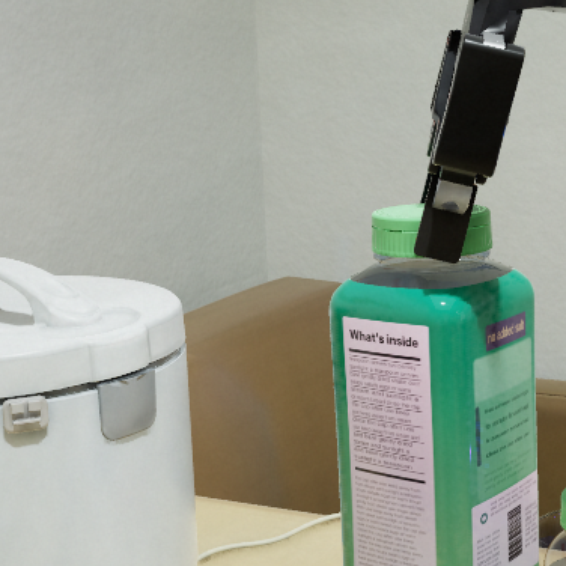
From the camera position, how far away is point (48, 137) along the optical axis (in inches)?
63.31

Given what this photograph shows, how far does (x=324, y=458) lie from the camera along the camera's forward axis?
5.520 ft

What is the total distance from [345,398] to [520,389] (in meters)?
0.085

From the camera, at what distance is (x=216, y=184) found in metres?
1.944

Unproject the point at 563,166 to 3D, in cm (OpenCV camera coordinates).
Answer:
(38.7, -16.1, 181.2)

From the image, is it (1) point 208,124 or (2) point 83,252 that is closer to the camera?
(2) point 83,252

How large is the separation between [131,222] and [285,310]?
0.234m

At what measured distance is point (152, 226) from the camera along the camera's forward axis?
181.0 cm

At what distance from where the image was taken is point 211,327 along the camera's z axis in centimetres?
164.6

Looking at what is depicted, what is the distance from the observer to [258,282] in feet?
6.789

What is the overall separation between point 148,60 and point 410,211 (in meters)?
1.193

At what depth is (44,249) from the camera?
5.297 ft

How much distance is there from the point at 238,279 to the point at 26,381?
45.50 inches

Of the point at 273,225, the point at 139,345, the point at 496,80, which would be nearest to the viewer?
the point at 496,80

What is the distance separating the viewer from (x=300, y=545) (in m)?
1.130

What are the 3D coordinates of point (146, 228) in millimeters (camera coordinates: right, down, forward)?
(-182, -74, 1798)

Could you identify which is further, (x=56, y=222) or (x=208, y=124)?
(x=208, y=124)
